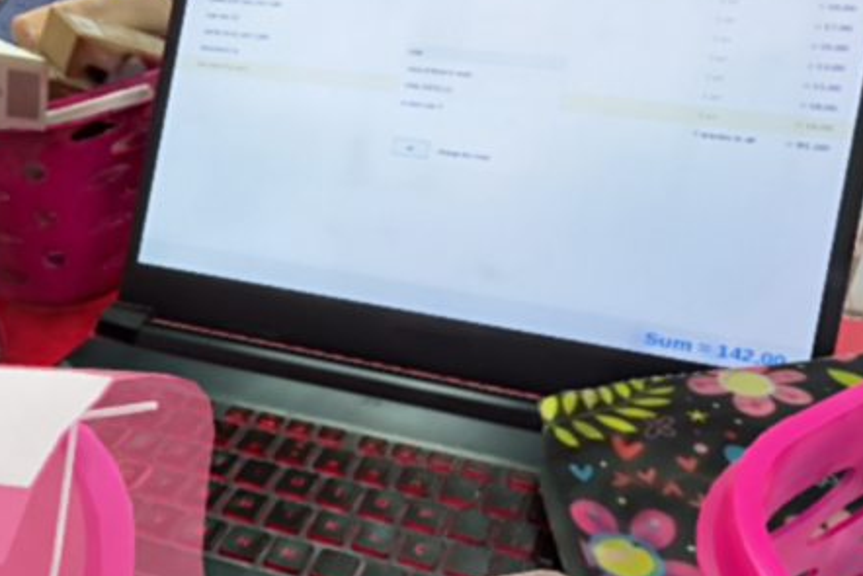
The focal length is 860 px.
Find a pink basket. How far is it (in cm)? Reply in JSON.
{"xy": [82, 159], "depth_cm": 48.3}
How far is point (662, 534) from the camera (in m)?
0.306
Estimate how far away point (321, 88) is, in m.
0.447
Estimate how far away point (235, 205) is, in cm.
45.8
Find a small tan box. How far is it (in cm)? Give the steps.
Location: (92, 41)
Edges: (91, 81), (108, 23)
Size in pixels = √((108 − 91)² + (81 − 23)²) = 60 px
Real size ≈ 3.5 cm
Depth = focal length × real size / size in pixels = 860 × 3.5 / 60 = 50.2 cm
